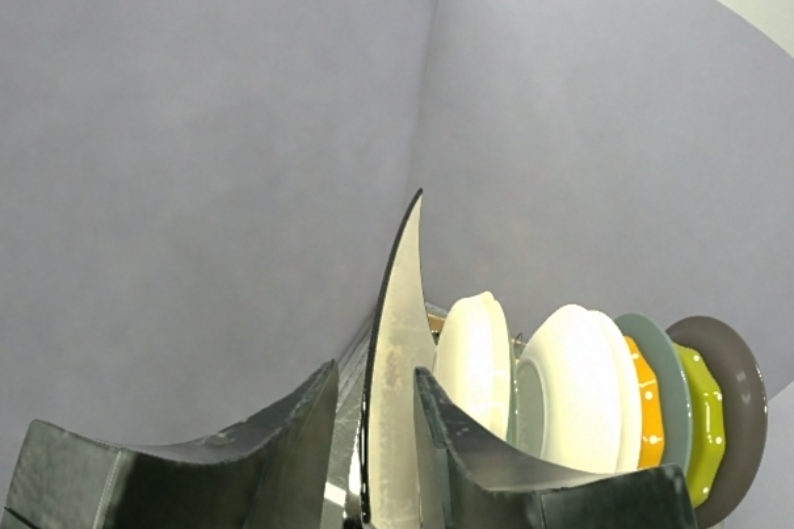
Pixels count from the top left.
Prompt: What forward advance puts the fingertips level with pixel x=487, y=345? Answer in a sentence.
Response: The approach depth from the fingertips to pixel x=487, y=345 is about 3.6 cm.

Prompt: How big is the sideways gap from the hand to the muted teal plate at pixel x=648, y=344, and which way? Answer in a sentence.
Response: Lining my fingers up with the muted teal plate at pixel x=648, y=344 takes a sideways move of 21.4 cm to the right.

Prompt: Relative to the gripper, how far over to the left or right is pixel x=372, y=133? Answer in a sentence.
Response: Seen from the wrist camera, pixel x=372, y=133 is offset from the fingertips by 2.2 cm to the left.

Prompt: L/R offset to pixel x=487, y=345 from the tips? Answer in a sentence.
Response: The lateral shift required before the jaws line up with pixel x=487, y=345 is 6.1 cm to the right.

Prompt: Along the gripper's pointing direction, would the muted teal plate at pixel x=648, y=344 lie beyond a 3 cm advance?
Response: Yes.

